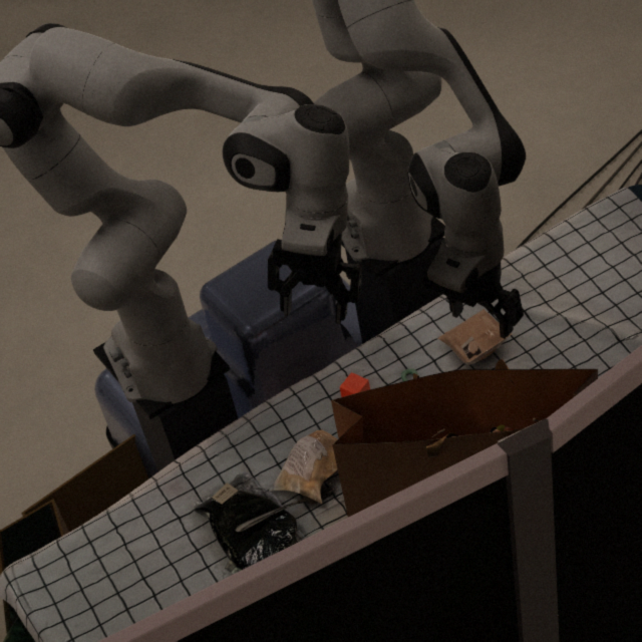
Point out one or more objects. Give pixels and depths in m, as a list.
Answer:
- silver utensil (251,521): 2.474 m
- packaged bread (473,348): 2.639 m

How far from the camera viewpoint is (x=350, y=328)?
3.209 meters

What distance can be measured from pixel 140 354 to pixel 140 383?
6.9 centimetres

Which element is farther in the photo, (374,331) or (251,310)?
(374,331)

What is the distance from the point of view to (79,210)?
240.9 centimetres

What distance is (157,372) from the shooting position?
2.654 m

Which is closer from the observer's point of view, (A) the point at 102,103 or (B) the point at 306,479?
(A) the point at 102,103

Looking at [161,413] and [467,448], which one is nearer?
[467,448]

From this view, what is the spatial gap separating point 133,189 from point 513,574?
125.4 cm

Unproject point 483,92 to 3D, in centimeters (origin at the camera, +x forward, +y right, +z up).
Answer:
(232.2, 24.6, 34.6)

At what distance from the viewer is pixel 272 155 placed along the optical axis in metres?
2.104

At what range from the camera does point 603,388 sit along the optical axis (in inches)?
49.83

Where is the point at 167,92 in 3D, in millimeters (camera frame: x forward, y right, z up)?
(2200, -221, 328)

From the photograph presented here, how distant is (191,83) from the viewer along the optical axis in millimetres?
2220

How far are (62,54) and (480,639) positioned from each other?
1.124m

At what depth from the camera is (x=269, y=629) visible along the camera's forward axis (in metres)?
1.259

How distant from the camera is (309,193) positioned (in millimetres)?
2124

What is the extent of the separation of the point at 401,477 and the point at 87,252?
61.5cm
